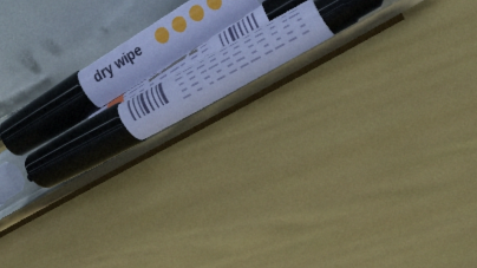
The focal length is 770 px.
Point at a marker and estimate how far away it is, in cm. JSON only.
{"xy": [201, 76], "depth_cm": 27.6}
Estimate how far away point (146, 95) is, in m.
0.283
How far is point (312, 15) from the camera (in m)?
0.264
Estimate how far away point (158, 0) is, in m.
0.352
